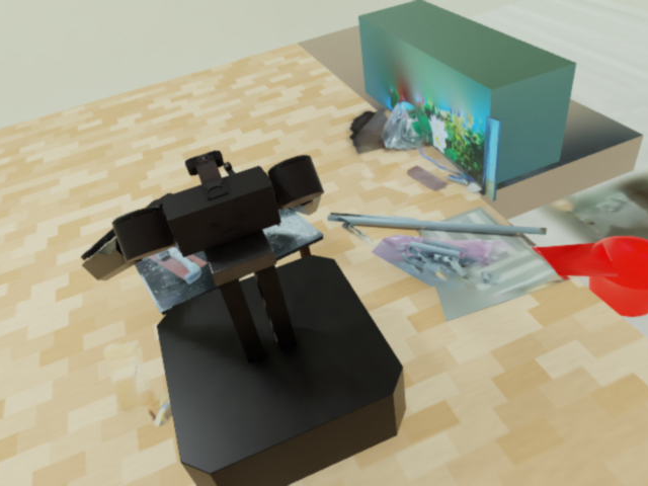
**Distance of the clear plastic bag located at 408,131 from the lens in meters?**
Roughly 2.58 m.

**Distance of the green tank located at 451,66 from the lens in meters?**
Roughly 2.21 m.

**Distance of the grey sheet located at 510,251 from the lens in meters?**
Roughly 1.97 m.

